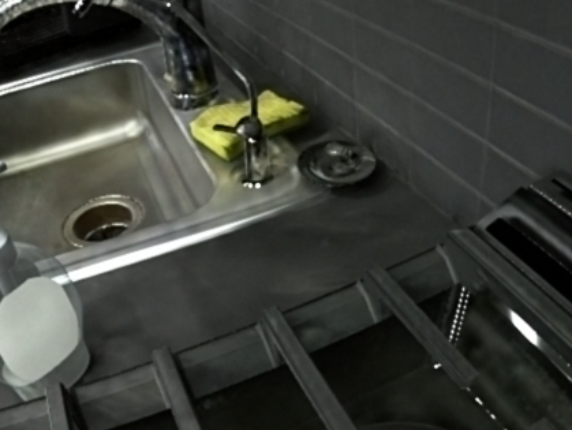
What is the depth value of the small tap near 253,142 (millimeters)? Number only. 528
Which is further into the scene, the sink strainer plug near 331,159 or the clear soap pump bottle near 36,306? sink strainer plug
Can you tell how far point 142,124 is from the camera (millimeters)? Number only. 926
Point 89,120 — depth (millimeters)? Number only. 905
